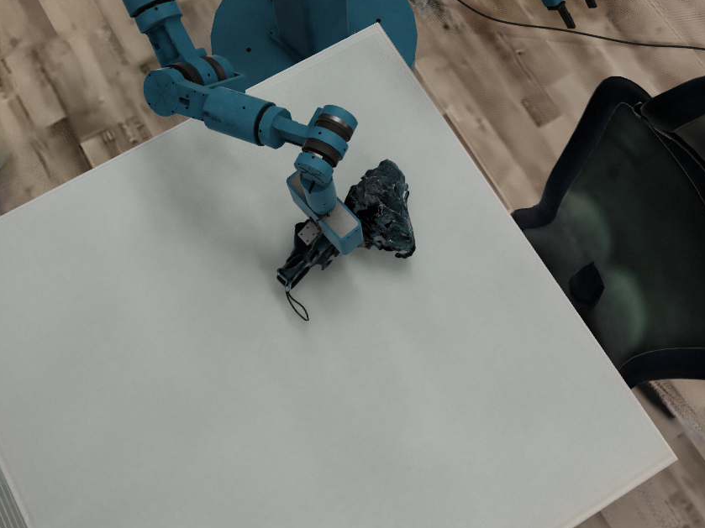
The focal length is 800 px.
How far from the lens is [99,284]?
1.48m

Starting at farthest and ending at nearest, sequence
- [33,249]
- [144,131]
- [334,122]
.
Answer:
[144,131] > [33,249] > [334,122]

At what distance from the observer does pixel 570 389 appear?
1.40 m

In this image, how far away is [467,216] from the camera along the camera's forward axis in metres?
1.50

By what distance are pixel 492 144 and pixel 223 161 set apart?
1066mm

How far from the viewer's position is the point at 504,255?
1.48 m

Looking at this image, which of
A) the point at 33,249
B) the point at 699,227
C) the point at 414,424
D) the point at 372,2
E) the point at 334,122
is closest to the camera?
the point at 334,122

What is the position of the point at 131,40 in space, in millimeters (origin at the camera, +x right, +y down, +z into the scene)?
(-684, -693, 2499)

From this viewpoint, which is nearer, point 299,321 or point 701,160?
point 701,160

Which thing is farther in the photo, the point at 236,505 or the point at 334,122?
the point at 236,505

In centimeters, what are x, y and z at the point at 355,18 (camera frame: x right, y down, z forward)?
(0.9, -66.9, 217.9)

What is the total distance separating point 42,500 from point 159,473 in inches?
7.84

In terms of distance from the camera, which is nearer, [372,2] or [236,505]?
[236,505]

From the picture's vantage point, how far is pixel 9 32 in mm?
2517

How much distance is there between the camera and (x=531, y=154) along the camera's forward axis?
7.721 ft

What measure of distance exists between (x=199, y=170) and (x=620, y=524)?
54.45 inches

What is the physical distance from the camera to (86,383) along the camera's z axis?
1425mm

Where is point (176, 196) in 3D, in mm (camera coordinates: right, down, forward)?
(-333, -127, 1527)

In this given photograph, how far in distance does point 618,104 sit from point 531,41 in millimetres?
1212

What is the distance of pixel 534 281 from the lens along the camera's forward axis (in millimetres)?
1460

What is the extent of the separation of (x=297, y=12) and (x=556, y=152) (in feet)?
2.92

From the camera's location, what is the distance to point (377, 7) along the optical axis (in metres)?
2.19

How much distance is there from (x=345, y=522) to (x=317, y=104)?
786 mm
